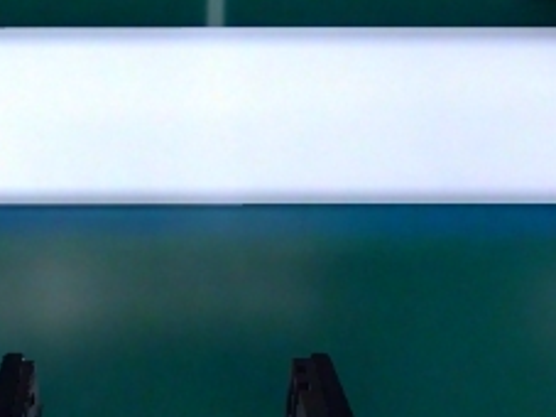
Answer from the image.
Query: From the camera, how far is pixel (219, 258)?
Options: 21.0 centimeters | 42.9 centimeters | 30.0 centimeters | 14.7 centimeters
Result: 21.0 centimeters
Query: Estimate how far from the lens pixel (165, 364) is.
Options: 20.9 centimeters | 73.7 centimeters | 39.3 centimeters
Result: 20.9 centimeters
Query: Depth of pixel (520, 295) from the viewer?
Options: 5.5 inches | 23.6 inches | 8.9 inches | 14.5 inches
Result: 8.9 inches
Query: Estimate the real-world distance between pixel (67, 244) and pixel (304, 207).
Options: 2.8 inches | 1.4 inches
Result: 2.8 inches
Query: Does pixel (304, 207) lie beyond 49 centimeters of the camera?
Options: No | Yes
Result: No
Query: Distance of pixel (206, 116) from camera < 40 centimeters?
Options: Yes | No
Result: Yes
